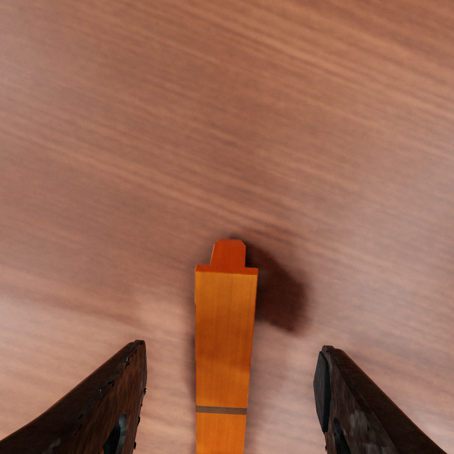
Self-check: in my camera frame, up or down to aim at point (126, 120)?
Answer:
up
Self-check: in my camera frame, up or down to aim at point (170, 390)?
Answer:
down
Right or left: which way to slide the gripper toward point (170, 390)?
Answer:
left
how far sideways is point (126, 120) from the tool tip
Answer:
left 2.7 centimeters
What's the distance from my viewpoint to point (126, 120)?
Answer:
9.5 centimeters
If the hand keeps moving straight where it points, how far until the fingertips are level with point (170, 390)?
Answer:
0.9 centimeters
